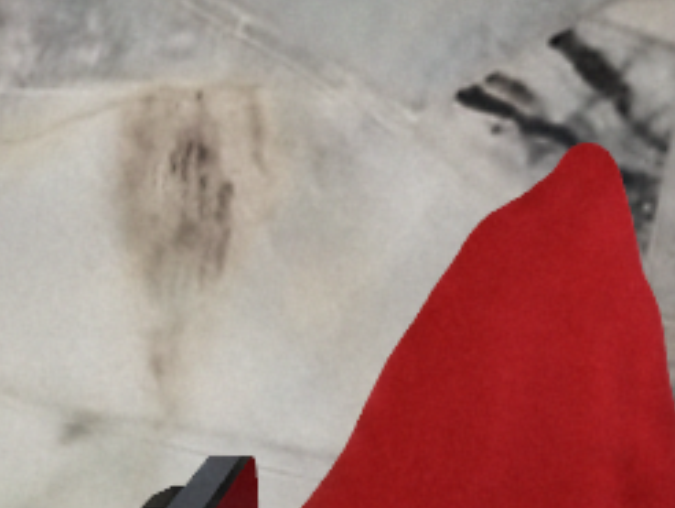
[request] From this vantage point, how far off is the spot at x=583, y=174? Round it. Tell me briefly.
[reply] About 9 in.
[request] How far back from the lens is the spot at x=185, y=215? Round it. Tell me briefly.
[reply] Around 34 in.
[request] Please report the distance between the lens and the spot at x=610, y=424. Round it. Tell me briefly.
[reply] Roughly 9 in.
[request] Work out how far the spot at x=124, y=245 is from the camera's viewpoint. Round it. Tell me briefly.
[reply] Maybe 34 in.
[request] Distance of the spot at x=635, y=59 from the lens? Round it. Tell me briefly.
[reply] Roughly 32 in.
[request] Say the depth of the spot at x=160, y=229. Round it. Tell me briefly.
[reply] Somewhere near 34 in.
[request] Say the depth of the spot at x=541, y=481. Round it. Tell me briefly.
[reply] Close to 9 in.
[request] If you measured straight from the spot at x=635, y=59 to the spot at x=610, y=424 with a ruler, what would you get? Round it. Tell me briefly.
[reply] It comes to 25 in.
